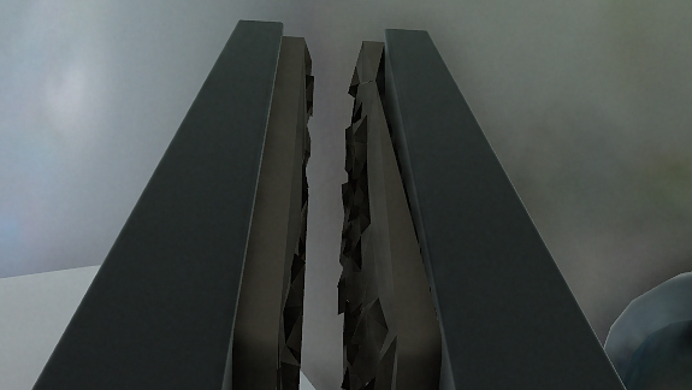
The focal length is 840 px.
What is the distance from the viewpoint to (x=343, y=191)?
0.262 ft

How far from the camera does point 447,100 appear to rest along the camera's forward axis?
2.41 inches

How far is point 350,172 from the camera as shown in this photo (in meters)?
0.07

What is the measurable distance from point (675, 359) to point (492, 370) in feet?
0.14

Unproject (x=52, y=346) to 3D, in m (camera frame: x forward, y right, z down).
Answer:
(0.094, -0.033, 0.017)

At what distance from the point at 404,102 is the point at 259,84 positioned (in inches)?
0.42

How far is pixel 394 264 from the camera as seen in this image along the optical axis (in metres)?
0.04

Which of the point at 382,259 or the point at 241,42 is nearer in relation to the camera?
the point at 382,259

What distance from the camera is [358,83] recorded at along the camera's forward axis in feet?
0.24

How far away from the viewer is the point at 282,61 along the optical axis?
69mm

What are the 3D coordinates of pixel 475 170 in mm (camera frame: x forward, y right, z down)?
(51, 8, -2)

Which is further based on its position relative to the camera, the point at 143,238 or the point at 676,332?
the point at 676,332

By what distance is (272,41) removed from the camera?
71mm

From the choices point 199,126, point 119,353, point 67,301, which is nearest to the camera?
point 119,353

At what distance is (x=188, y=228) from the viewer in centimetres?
4.3

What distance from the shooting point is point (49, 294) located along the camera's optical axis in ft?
0.35

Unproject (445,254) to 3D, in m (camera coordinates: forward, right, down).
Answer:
(0.042, 0.005, 0.003)

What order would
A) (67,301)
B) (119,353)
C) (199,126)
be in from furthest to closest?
(67,301) > (199,126) > (119,353)

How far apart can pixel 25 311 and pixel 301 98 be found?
0.181 feet

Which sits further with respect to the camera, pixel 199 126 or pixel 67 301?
pixel 67 301
